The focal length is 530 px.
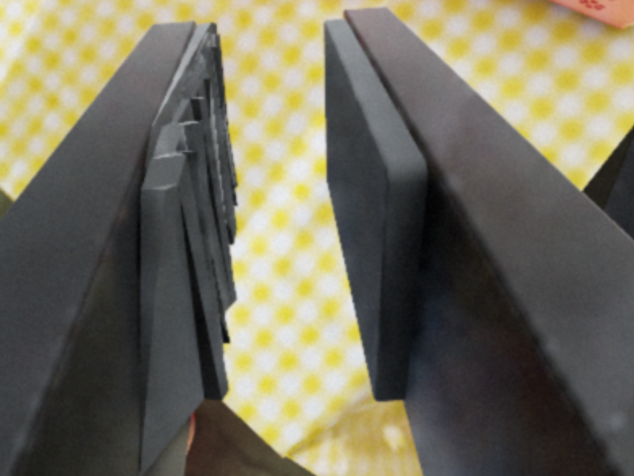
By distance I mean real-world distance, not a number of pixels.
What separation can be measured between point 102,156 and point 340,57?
3.2 centimetres

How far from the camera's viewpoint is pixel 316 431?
319 mm

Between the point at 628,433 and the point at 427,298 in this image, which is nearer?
the point at 628,433

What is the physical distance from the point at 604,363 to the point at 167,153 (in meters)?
0.033

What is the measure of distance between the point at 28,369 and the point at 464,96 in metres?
0.040

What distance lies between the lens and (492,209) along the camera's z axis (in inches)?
1.30

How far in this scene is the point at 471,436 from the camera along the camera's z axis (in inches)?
1.39

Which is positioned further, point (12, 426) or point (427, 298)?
point (427, 298)

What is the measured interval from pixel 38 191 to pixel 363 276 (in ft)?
0.106

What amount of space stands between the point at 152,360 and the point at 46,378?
1.4cm

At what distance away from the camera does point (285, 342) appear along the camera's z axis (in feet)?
1.050

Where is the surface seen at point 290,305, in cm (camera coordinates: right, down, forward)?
(-1.7, 3.9, 31.9)

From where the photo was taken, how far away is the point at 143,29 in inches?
12.89

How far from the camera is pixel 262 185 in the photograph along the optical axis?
1.049 ft

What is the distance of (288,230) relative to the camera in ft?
1.044

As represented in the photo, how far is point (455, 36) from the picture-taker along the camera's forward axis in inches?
11.94

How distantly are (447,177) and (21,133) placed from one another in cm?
37.5

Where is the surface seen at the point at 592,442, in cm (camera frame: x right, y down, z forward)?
(1.0, 0.7, 2.1)

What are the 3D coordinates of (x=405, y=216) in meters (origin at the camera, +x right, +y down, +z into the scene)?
(0.007, -0.002, 0.042)

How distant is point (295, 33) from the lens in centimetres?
31.5
